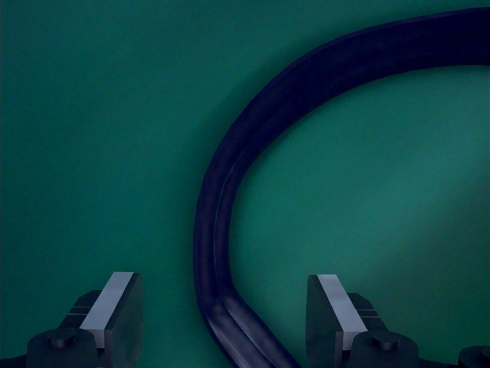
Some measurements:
- fingers to point x=303, y=219 forward along the gripper's pointing direction (metres): 0.04
- left or right from the fingertips to point x=447, y=194: right
- gripper tip distance to point x=233, y=19 (metres): 0.09
- gripper advance to level with point x=447, y=194 (metres): 0.05
- left or right from the fingertips to point x=303, y=219: right
